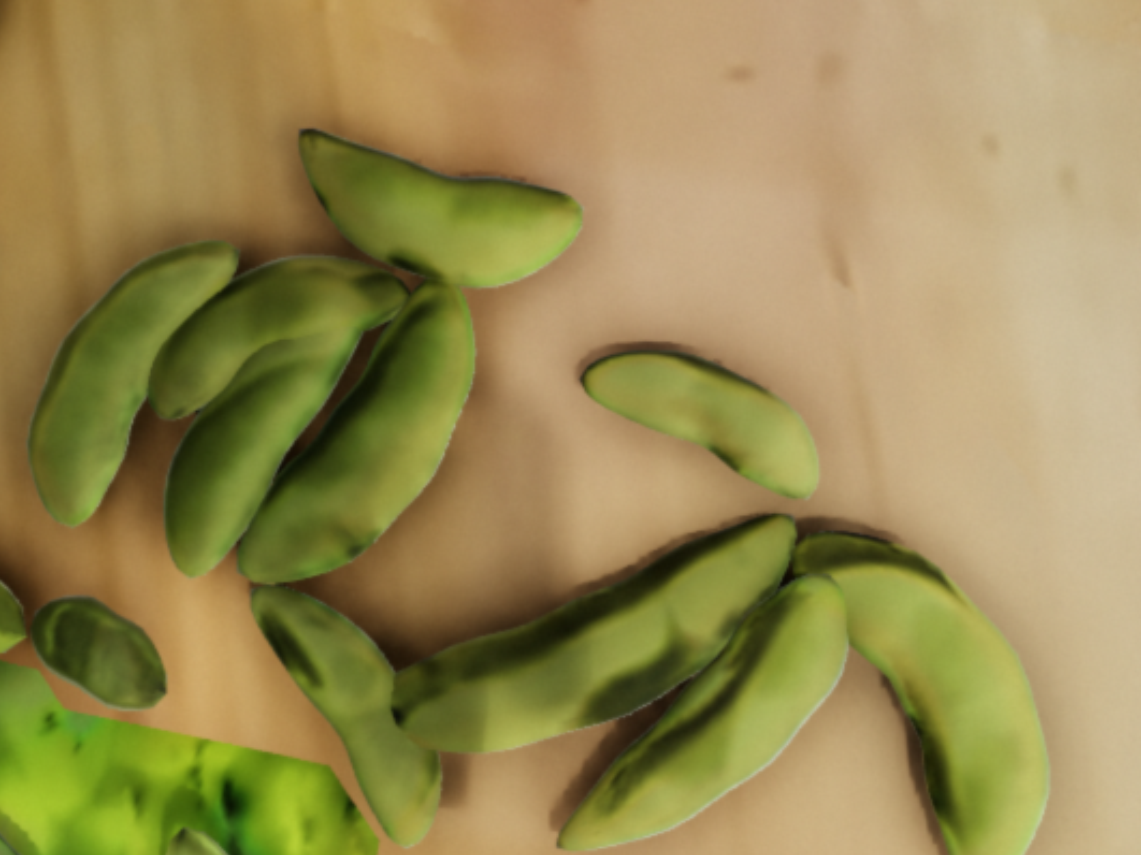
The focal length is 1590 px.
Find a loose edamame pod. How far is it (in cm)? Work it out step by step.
Pixel: (652, 791)
Endpoints: (617, 844), (844, 594)
Span in the image = sqrt((844 - 617)^2 + (844 - 594)^2) = 338 px
Actual span: about 4.5 cm
Depth = focal length * actual span / span in the image = 1590 * 4.5 / 338 = 21.2 cm
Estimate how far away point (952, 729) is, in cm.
20.7
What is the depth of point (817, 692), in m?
0.211
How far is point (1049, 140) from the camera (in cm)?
21.7
